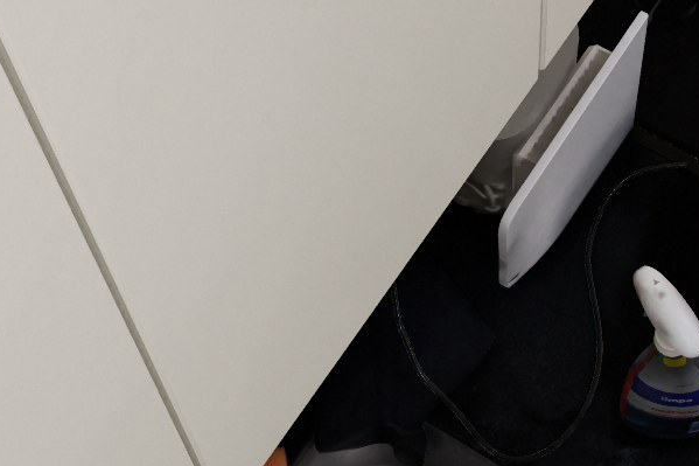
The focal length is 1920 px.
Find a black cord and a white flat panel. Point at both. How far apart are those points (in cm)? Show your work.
Black cord: at (598, 336), depth ≈ 187.6 cm
White flat panel: at (526, 235), depth ≈ 179.3 cm
Gap in the image plane ≈ 12.0 cm
Depth gap = 187.6 - 179.3 = 8.3 cm
Distance = sqrt(gap in the image plane^2 + depth gap^2) = sqrt(12.0^2 + 8.3^2) = 14.6 cm
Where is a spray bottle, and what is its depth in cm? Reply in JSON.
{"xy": [692, 400], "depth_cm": 174.0}
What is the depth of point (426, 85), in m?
1.01
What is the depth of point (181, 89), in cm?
74.8
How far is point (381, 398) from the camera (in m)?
1.88
